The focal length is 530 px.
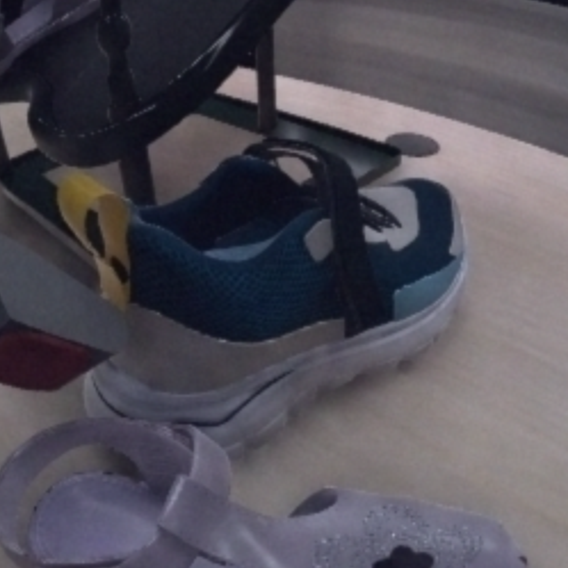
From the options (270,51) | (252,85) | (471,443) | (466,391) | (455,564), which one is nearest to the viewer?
(455,564)

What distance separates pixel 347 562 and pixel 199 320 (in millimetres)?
91

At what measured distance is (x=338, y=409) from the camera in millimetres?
230

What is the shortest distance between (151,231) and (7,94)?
0.231 meters

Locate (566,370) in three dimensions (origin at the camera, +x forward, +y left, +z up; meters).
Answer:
(0.240, -0.143, -0.044)

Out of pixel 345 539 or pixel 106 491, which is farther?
pixel 106 491

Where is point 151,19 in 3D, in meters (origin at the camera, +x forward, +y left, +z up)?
(0.284, 0.079, 0.159)

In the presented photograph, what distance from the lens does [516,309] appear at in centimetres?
27.7

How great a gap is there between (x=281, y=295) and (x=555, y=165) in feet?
1.157

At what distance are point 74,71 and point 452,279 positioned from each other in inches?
9.75

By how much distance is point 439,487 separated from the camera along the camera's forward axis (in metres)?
0.196

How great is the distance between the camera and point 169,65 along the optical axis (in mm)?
249

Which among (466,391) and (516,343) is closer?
(466,391)

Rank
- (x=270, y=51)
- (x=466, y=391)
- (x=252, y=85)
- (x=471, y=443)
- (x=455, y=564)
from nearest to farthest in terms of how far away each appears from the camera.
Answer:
(x=455, y=564) → (x=471, y=443) → (x=466, y=391) → (x=270, y=51) → (x=252, y=85)

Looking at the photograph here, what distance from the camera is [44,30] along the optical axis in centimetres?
30.5

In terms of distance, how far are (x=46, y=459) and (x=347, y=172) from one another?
5.97 inches

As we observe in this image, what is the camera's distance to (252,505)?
7.63 inches

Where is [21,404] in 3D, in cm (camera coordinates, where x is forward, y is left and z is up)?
(23.1, 12.7, -6.0)

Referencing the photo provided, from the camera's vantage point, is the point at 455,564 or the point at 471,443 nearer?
the point at 455,564

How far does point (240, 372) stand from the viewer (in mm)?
195

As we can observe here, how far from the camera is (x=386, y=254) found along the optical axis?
22.4cm

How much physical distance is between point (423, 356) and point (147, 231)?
15.3 centimetres

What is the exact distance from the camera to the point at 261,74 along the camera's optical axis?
437 millimetres
